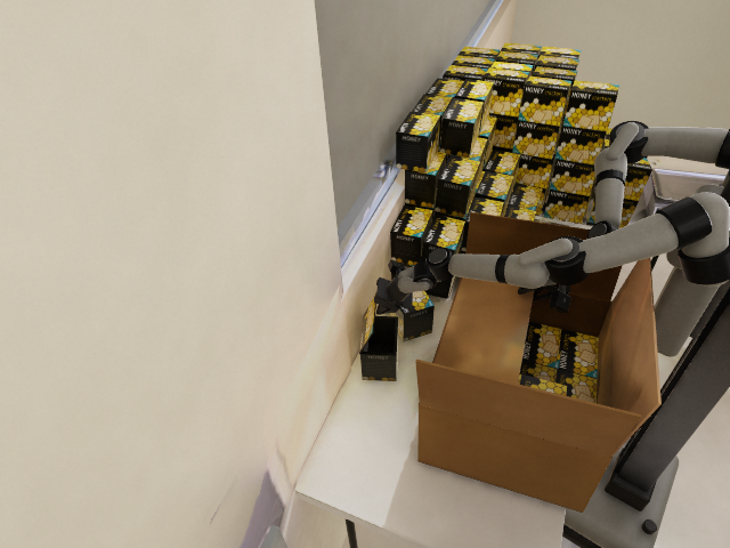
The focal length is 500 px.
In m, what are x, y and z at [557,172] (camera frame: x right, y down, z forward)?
(0.710, -0.373, 1.836)

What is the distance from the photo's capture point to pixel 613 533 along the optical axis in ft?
5.46

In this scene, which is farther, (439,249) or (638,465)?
(638,465)

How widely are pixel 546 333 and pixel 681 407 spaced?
42.8 centimetres

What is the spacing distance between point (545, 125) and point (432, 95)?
16.45 inches

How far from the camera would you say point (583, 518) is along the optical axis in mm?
1705

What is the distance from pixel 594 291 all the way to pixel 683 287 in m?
0.20

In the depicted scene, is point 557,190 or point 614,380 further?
point 557,190

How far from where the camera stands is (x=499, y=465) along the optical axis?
1.13 meters

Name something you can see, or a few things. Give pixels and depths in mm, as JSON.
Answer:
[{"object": "large open brown carton", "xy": [453, 396], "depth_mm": 996}, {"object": "open black box", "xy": [373, 367], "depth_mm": 1396}]

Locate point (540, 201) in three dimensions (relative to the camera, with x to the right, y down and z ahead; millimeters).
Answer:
(683, -282, 1938)

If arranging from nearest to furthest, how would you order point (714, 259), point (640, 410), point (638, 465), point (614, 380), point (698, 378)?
point (640, 410) < point (714, 259) < point (614, 380) < point (698, 378) < point (638, 465)

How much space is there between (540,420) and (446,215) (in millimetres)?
815

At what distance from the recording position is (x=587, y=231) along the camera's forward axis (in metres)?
1.19

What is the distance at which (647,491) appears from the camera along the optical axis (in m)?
1.67

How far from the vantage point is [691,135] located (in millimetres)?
1134

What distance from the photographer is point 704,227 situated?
93.1cm

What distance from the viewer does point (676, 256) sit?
109.5cm
